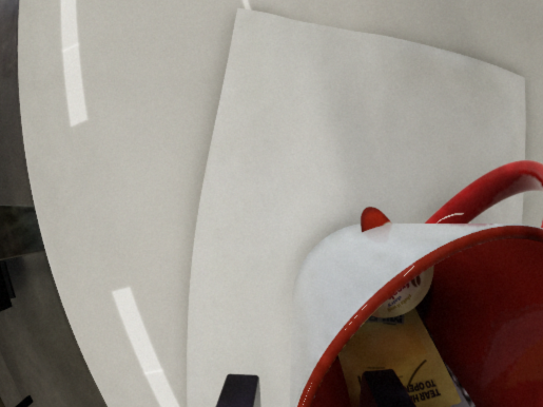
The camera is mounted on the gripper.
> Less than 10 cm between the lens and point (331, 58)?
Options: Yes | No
No
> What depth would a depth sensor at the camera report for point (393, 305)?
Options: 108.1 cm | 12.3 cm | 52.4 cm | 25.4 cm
12.3 cm
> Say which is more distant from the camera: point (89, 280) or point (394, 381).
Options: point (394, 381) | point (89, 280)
point (89, 280)
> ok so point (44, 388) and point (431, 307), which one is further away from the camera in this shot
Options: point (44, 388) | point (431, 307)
point (44, 388)
